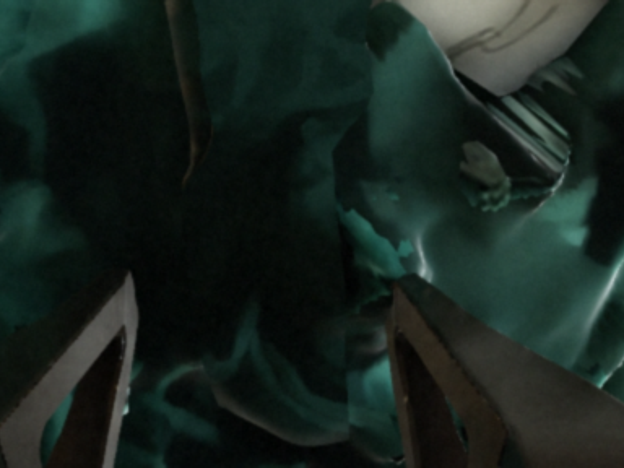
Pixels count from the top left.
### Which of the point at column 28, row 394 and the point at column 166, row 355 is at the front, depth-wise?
Of the point at column 28, row 394 and the point at column 166, row 355, nearest the camera position is the point at column 28, row 394.

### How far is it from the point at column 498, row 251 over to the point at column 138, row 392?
The Euclidean distance from the point at column 498, row 251 to the point at column 138, row 392 measures 95 mm.

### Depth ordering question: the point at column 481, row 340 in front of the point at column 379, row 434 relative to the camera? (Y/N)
Y

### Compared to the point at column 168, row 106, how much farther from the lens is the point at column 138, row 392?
From the camera, the point at column 138, row 392 is more distant than the point at column 168, row 106 by 29 mm.

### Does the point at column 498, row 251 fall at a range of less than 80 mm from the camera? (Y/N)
N

